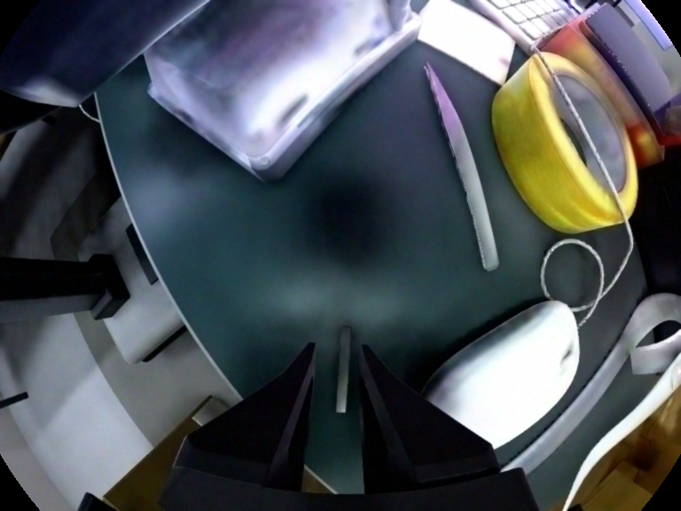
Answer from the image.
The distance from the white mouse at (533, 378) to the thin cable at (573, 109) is 13.2 cm.
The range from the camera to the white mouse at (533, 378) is 9.9 cm.
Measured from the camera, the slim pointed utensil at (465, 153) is 12.9 cm away.
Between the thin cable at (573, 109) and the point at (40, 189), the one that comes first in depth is the thin cable at (573, 109).
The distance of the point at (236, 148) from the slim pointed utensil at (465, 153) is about 11.6 cm.
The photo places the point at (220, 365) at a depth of 12.6 cm.
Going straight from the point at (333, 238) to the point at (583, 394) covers 21.2 cm.
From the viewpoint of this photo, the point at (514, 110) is 10.9 cm away.
